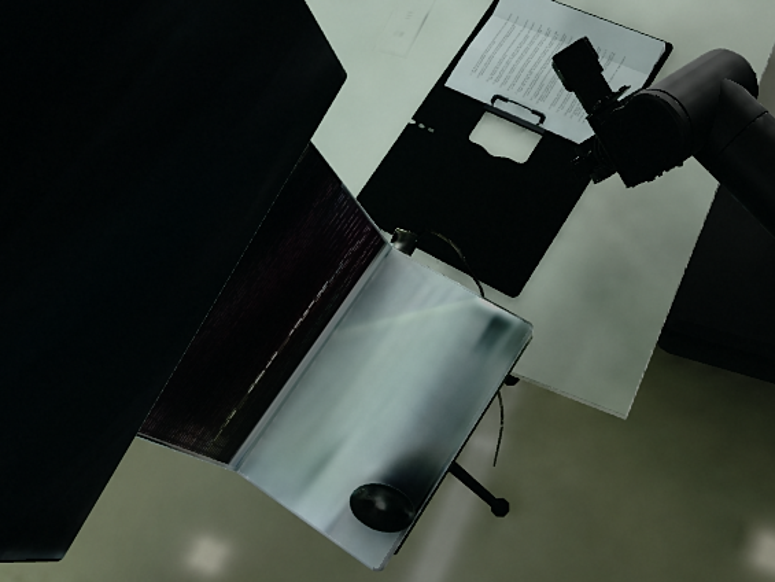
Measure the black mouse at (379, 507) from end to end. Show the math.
Physical size ~ 7.6 cm
Edge pixels: (349, 507), (414, 507)
Size in the image = 414 - 349 = 65 px
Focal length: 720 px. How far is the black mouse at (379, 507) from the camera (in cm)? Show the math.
Depth = focal length * physical size / size in the image = 720 * 7.6 / 65 = 84.2 cm
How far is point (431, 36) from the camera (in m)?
1.25
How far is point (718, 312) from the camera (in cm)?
151.9
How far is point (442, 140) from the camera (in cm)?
117.8
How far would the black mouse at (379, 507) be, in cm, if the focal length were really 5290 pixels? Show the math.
Depth = focal length * physical size / size in the image = 5290 * 7.6 / 65 = 618.5 cm
